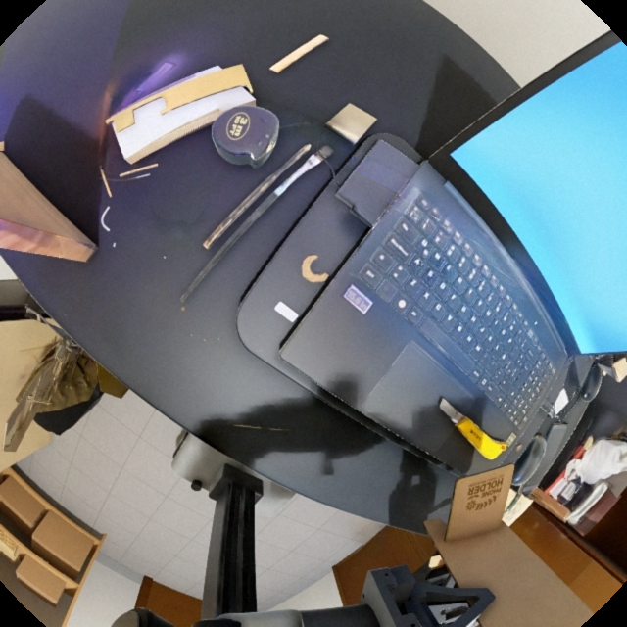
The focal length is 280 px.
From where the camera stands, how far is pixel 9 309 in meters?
0.543

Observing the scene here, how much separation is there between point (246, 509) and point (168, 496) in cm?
66.8

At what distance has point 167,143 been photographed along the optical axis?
0.220m

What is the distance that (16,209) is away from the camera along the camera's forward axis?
0.370 feet

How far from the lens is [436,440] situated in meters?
0.276

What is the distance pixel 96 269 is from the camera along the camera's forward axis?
227 mm

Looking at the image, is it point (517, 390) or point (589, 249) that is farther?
point (517, 390)

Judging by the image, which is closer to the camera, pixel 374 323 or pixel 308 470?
pixel 374 323

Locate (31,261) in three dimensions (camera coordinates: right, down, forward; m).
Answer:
(-0.324, -0.060, 0.208)

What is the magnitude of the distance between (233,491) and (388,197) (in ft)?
2.957

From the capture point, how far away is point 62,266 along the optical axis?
0.715 ft

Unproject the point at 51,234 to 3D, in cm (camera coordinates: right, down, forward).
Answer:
(-19.7, -5.9, 14.3)

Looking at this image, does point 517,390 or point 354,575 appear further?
point 354,575

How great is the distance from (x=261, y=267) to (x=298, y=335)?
73 millimetres

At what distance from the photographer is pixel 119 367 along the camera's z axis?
24.3 cm

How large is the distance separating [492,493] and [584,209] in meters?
0.271

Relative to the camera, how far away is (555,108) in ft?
0.360
